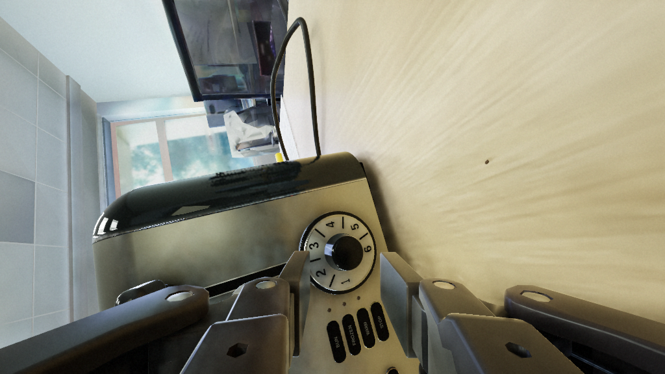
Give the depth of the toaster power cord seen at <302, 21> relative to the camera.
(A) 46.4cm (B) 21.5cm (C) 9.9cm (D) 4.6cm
B

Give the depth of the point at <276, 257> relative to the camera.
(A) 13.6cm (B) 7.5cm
A

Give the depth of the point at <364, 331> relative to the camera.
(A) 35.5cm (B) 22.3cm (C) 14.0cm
C

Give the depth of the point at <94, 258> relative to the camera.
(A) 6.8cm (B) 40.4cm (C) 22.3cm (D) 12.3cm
D

